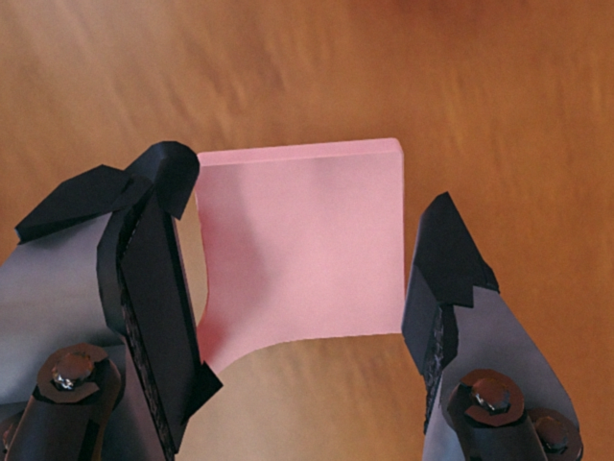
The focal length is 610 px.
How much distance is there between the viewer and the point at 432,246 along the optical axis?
0.12 metres

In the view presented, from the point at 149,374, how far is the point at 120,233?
0.092 feet

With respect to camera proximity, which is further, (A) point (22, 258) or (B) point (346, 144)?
(B) point (346, 144)

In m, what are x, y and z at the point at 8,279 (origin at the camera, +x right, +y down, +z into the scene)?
(-0.040, 0.007, 0.083)

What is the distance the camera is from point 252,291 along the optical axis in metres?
0.13

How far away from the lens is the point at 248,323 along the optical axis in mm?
133

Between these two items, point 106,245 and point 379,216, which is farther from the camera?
point 379,216

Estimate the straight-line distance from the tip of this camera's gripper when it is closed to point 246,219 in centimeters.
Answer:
1.6

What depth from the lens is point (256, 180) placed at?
0.394 feet

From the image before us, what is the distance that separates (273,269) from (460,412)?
2.19 inches

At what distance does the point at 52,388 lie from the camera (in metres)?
0.07

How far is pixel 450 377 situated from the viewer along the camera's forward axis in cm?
9.4

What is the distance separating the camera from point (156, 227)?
0.10 m

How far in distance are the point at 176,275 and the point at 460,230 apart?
54 mm

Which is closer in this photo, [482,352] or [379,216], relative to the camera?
[482,352]

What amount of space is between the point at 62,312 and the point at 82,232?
0.01 metres

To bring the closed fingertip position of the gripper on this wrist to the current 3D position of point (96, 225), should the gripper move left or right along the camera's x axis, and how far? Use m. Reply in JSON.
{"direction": "left", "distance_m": 0.031}

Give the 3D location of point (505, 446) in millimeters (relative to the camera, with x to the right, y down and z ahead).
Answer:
(25, 27, 76)

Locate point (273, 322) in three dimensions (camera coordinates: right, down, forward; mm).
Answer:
(-7, 20, 133)

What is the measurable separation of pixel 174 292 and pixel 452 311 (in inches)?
1.94

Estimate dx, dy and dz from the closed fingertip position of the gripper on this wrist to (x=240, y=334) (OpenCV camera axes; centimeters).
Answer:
(-1.5, 2.4, 0.1)

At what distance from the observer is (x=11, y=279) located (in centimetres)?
8.3

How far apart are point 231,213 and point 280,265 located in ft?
0.05

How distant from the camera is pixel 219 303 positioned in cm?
13.1
